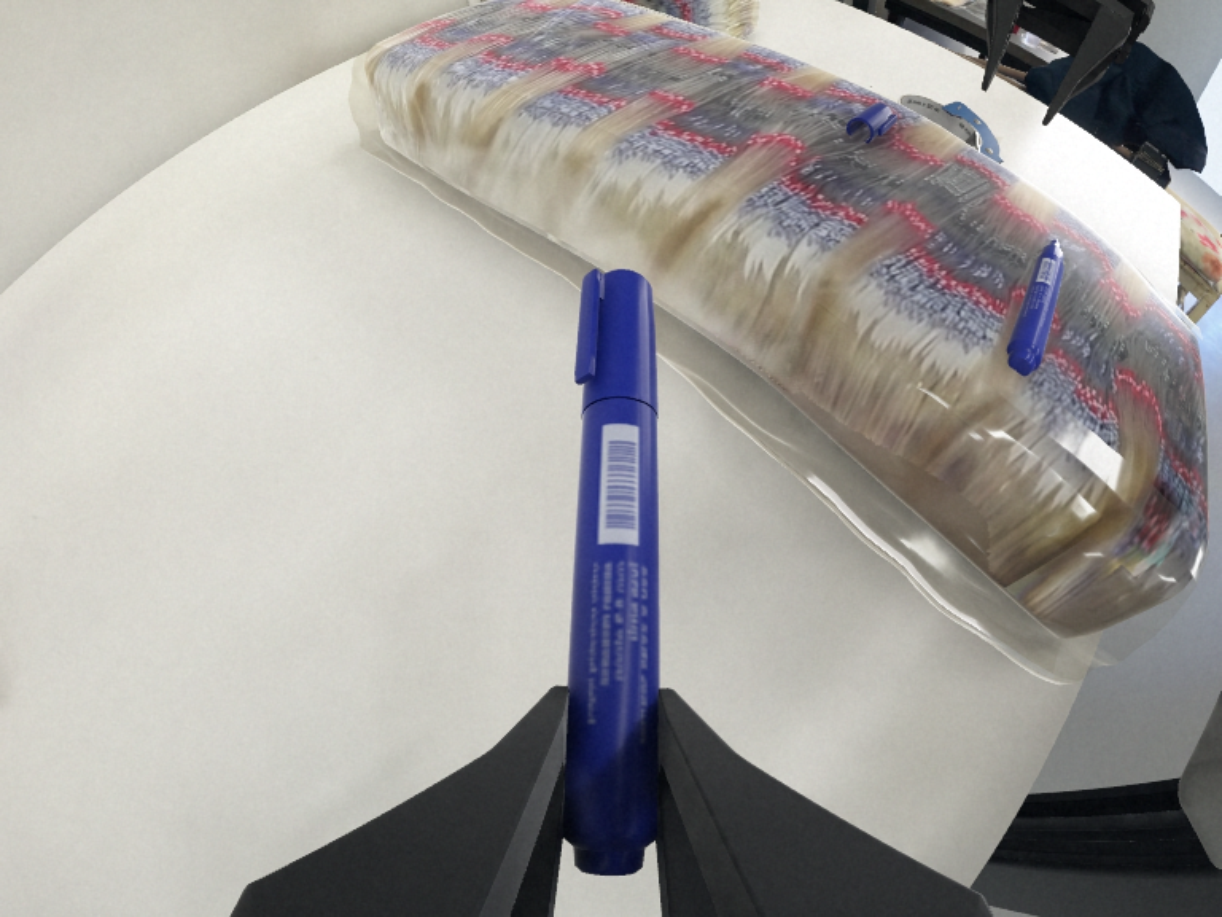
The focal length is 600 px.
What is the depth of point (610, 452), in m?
0.12
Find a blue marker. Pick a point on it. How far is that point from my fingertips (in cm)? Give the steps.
Where the fingertips would meet: at (612, 712), depth: about 10.6 cm
Blue marker: at (618, 830), depth: about 8.5 cm
Forward = object depth - fingertip depth = 8.5 - 10.6 = -2.1 cm
Right of the fingertips: about 0.1 cm
Down from the fingertips: about 1.2 cm
Total distance = sqrt(forward^2 + right^2 + down^2) = sqrt((-2.1)^2 + 0.1^2 + 1.2^2) = 2.4 cm
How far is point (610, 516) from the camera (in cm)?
11.2
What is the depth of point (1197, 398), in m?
0.21
